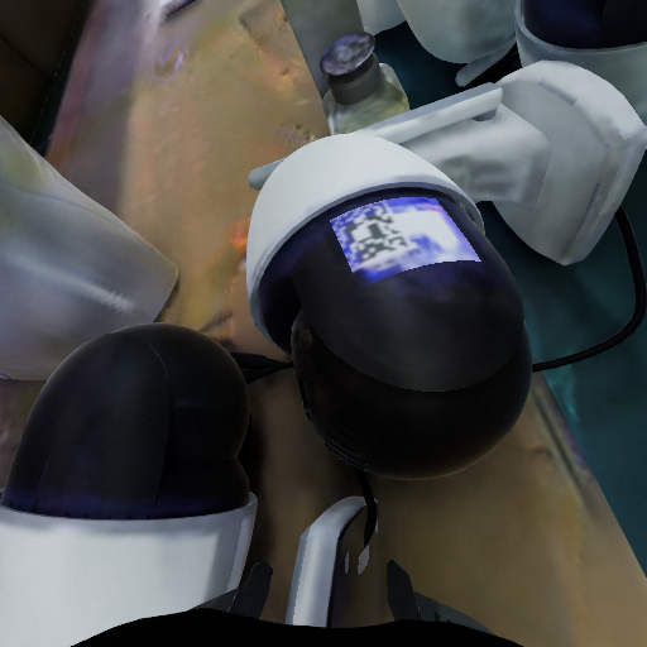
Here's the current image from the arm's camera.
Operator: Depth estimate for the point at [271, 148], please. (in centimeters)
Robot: The camera is 32.7 centimeters from the point at [271, 148].
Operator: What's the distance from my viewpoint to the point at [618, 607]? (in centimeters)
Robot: About 13.4 centimeters.
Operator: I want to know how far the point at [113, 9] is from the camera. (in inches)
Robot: Looks like 27.2 inches.
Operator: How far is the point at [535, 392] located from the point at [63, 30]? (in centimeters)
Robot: roughly 106.4 centimeters
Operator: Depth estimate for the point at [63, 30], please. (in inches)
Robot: About 29.0 inches from the camera.
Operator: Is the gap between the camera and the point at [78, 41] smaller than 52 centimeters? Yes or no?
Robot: no
